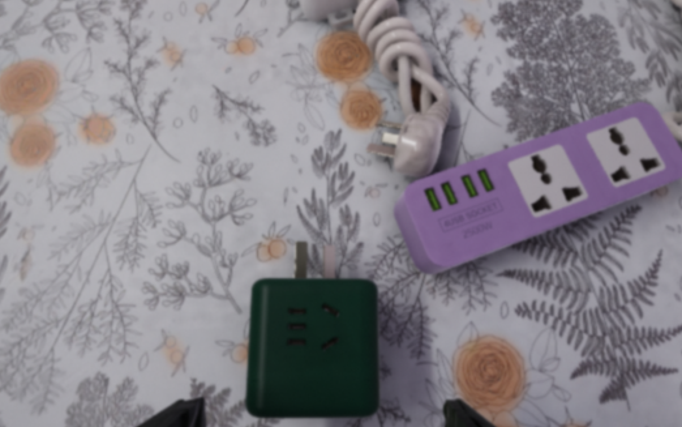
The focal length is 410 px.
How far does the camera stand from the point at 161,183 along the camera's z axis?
245 mm

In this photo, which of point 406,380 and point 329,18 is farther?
point 329,18

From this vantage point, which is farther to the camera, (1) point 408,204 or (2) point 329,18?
(2) point 329,18

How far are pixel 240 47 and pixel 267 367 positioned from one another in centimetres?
20.5

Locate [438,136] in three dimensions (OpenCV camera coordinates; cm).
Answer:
(5.5, -4.3, 23.1)

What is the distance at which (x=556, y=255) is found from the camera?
0.244 m

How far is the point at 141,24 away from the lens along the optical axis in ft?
0.892

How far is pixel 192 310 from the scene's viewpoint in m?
0.227

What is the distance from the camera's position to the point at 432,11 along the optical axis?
0.930ft

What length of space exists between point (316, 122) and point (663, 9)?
26.0 centimetres

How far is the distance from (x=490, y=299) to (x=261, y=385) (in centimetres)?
14.0

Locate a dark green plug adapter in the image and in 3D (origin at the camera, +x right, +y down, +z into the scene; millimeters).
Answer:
(333, 345), at (-3, 55, 171)

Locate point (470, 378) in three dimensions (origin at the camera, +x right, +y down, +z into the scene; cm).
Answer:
(7.1, 9.1, 22.4)

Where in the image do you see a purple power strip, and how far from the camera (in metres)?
(629, 161), 0.227 metres

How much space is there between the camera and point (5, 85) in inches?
10.12

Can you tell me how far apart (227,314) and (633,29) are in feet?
1.081

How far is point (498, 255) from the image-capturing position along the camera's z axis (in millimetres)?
242

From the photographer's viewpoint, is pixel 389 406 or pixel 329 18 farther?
pixel 329 18

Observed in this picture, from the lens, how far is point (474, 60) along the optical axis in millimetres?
275
